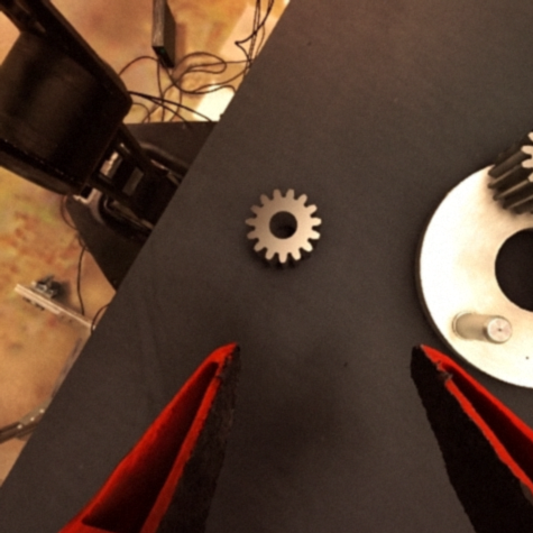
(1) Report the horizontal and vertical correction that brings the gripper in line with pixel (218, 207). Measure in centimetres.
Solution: 6.4cm to the left; 3.6cm up
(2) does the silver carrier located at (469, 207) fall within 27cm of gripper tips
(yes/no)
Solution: yes
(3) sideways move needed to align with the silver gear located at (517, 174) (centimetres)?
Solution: 10.7cm to the right
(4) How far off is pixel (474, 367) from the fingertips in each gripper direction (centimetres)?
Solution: 9.8cm to the right; 4.8cm down; 5.2cm forward
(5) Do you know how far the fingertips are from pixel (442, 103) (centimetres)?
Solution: 18.8cm
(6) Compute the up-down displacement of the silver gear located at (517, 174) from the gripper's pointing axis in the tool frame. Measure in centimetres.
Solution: 5.7cm up
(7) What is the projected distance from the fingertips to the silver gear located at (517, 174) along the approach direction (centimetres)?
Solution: 8.5cm
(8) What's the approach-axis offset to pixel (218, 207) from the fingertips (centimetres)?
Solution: 10.4cm
